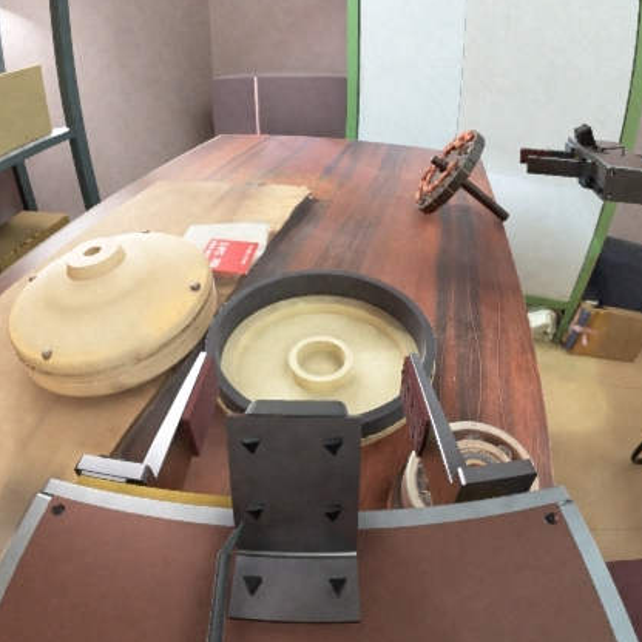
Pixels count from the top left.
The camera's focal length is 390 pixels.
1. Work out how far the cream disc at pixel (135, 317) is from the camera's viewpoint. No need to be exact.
24 cm
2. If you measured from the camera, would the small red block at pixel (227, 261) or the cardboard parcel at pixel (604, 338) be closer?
the small red block
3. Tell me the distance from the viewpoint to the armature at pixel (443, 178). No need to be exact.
43 cm
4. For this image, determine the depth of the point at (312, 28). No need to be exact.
135 cm
